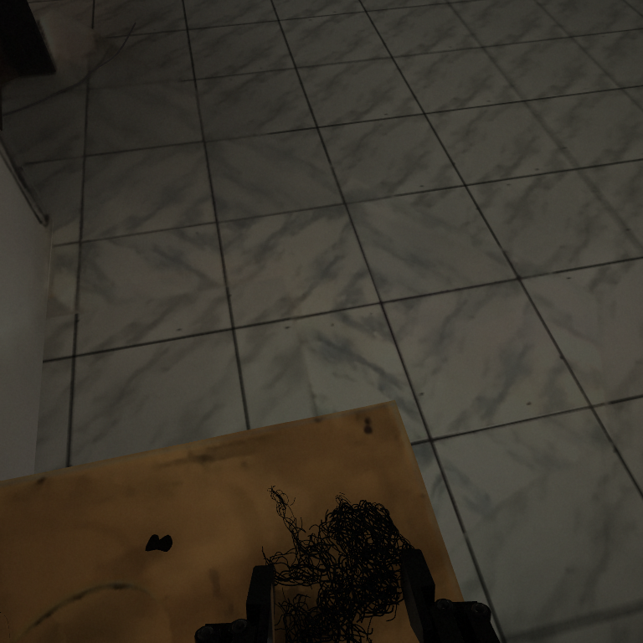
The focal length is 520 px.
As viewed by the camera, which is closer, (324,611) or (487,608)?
(487,608)

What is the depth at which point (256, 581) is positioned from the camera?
0.180 meters

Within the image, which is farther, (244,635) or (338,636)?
(338,636)

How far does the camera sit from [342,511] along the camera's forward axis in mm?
200

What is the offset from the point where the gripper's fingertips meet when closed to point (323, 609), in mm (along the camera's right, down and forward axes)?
(-5, 7, -7)

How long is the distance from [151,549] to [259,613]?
0.076 metres

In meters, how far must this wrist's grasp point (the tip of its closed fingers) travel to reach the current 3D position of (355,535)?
0.016

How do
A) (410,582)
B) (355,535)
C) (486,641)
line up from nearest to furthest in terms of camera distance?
(486,641) → (410,582) → (355,535)

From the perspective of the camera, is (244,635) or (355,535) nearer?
(244,635)

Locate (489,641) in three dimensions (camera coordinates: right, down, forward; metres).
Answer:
(0.047, 0.090, 0.148)

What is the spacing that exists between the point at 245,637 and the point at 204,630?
13 millimetres

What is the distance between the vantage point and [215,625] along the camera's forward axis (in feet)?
0.543

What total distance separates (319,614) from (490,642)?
6.0cm

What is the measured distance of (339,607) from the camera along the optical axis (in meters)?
0.178

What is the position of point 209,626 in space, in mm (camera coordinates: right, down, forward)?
(-34, 94, 161)

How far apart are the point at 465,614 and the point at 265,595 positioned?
64 mm

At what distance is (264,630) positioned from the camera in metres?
0.159

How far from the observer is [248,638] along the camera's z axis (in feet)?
0.512

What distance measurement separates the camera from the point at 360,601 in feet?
0.593

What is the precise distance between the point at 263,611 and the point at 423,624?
5.0 cm

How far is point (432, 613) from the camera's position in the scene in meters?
0.159

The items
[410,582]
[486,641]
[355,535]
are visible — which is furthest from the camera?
[355,535]

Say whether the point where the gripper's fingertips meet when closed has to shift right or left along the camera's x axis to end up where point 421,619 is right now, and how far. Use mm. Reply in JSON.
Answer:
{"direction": "right", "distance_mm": 24}

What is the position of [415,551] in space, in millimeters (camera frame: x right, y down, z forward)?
(34, 82, 188)

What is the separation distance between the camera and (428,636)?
15.3 centimetres
